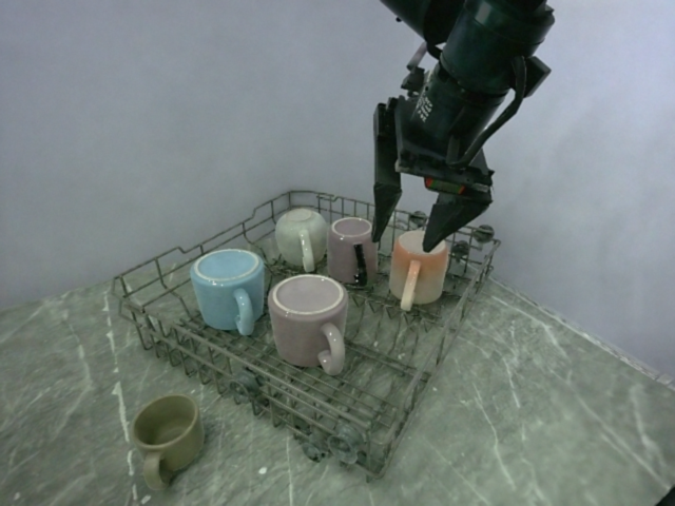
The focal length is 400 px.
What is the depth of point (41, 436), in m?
0.449
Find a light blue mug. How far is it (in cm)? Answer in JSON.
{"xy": [218, 298], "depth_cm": 54.4}
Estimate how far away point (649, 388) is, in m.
0.498
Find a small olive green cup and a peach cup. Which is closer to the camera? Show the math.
Small olive green cup: at (175, 425), depth ≈ 44.7 cm
Peach cup: at (420, 280), depth ≈ 60.7 cm
Depths: 44.7 < 60.7
Closer to the camera: small olive green cup
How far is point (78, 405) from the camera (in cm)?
48.6
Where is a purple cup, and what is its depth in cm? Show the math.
Location: (349, 255)
Edges: (352, 217), (352, 283)
Span in pixels = 283 - 217 = 66 px
Real span ≈ 11.7 cm
Distance from the camera = focal length × real span / span in pixels = 400 × 11.7 / 66 = 70.9 cm
